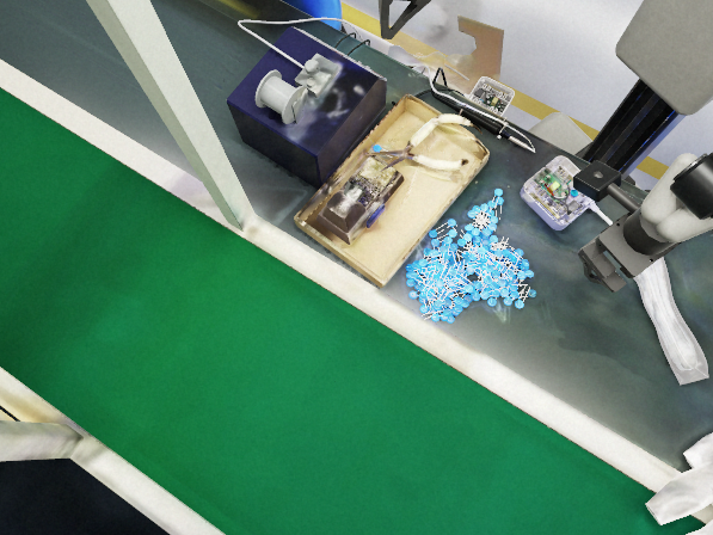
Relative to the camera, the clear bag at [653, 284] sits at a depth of 89.4 cm.
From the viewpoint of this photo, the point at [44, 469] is 86.4 cm away.
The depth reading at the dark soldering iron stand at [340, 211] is 89.9 cm.
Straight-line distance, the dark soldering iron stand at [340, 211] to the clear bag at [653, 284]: 49.8 cm.
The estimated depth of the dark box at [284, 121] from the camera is 84.8 cm.
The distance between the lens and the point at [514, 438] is 87.2 cm.
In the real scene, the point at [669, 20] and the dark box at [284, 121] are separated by 56.7 cm, point to point.
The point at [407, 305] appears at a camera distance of 92.7 cm.
